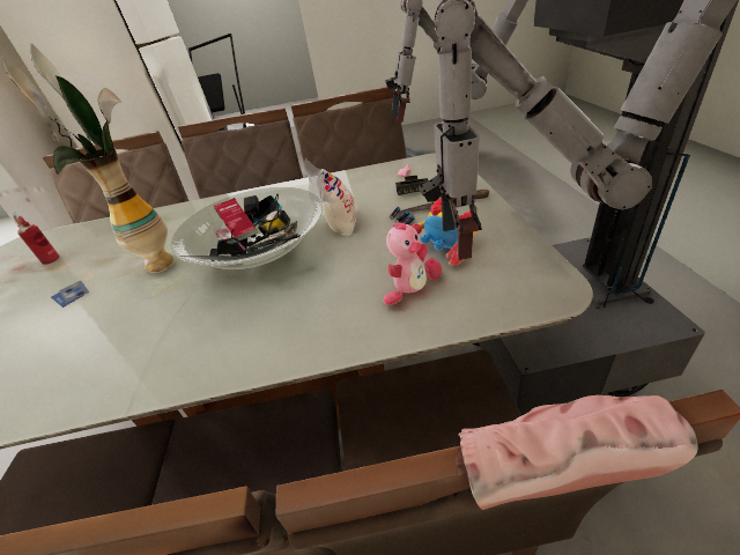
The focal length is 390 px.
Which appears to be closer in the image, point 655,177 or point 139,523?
point 139,523

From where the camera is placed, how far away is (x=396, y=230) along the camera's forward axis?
0.737 m

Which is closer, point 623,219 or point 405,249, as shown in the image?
point 405,249

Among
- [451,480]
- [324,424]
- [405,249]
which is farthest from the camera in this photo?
[324,424]

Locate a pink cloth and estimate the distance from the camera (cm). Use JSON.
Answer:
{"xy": [552, 458], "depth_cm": 32.7}

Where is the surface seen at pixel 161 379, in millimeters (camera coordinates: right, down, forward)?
(-390, 191, 721)

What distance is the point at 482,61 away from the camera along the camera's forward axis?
0.502 metres

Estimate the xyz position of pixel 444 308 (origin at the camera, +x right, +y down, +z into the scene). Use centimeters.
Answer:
(14.8, 6.1, 76.8)

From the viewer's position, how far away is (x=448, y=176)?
0.539m

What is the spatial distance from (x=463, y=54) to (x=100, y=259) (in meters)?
1.137

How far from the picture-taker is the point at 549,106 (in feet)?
1.653

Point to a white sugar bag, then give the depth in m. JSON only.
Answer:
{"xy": [335, 191], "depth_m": 0.990}

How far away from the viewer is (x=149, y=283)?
0.985m

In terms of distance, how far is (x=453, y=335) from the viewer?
2.320 feet

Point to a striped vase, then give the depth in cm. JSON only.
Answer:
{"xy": [146, 234], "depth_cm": 94.2}

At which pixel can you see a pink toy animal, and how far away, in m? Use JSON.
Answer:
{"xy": [409, 265], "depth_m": 0.761}

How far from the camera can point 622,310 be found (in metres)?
1.240

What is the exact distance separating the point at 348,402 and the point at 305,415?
116mm

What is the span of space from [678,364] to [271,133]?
1623 mm

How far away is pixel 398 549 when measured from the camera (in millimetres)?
641

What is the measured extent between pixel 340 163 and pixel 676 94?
1221 mm
